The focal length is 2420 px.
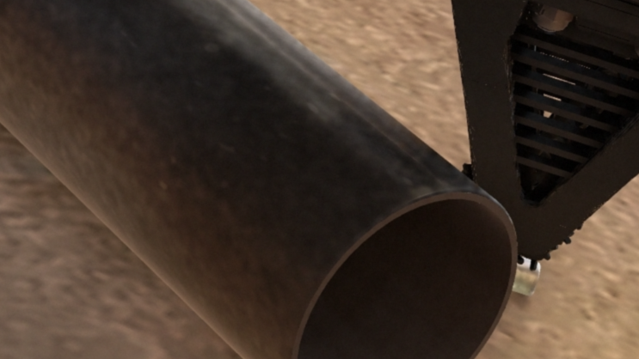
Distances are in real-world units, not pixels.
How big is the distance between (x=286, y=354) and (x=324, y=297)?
59mm

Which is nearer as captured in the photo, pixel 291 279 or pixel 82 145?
pixel 291 279

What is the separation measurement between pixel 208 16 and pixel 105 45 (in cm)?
2.2

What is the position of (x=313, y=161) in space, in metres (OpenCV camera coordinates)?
(-0.001, -0.004, 0.467)

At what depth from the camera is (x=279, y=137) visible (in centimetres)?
47.3

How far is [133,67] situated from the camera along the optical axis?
498mm

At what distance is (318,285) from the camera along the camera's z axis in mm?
452

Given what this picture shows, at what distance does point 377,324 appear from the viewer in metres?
0.51

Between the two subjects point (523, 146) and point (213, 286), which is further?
point (523, 146)

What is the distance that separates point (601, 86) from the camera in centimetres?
50.5

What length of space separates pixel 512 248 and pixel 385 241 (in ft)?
0.13

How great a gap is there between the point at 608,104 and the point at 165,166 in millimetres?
95

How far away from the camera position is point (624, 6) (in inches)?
18.85

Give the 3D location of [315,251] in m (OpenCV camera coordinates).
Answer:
(-0.001, 0.014, 0.455)

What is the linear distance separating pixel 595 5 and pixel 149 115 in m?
0.09

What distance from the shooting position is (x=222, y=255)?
1.544ft

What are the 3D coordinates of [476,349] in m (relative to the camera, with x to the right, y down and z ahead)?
(0.032, 0.035, 0.494)

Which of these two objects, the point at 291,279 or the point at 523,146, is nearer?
the point at 291,279

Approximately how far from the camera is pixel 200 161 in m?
0.48

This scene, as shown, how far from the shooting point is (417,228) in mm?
509

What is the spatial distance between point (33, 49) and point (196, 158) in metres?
0.06

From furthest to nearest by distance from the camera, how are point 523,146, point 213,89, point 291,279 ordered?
point 523,146 → point 213,89 → point 291,279

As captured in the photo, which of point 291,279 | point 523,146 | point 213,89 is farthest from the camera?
point 523,146
